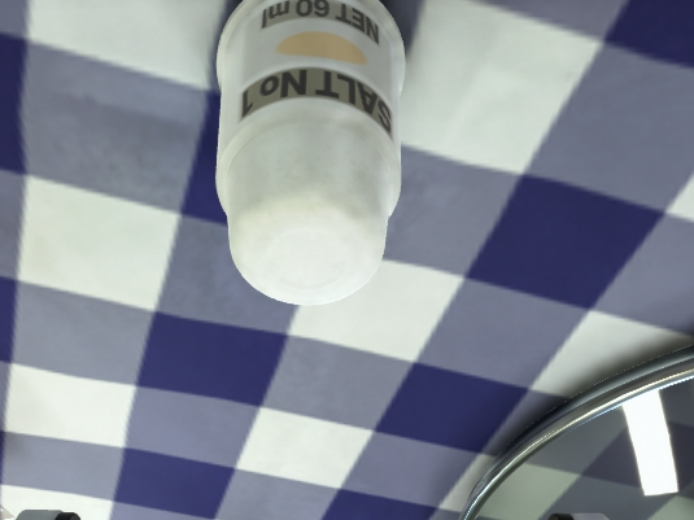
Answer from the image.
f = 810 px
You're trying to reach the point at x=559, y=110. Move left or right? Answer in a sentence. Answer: Aligning the TCP with the point at x=559, y=110 requires a shift to the right.
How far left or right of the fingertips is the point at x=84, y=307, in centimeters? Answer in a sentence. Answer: Compared with the fingertips, the point at x=84, y=307 sits off to the side by 7.0 cm to the left.
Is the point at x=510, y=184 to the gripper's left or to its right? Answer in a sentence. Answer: In this image, the point at x=510, y=184 sits on the gripper's right.
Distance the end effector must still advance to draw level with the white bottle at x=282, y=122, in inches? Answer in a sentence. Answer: Moving straight along its axis, the tool tip reaches the level of the white bottle at x=282, y=122 after 2.7 in.
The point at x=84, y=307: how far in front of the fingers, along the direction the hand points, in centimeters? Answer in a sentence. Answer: Along the gripper's pointing direction, the point at x=84, y=307 lies ahead of the fingertips by 12.1 cm.
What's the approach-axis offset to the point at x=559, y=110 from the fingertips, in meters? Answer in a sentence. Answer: The gripper's remaining advance to be level with the point at x=559, y=110 is 0.119 m.
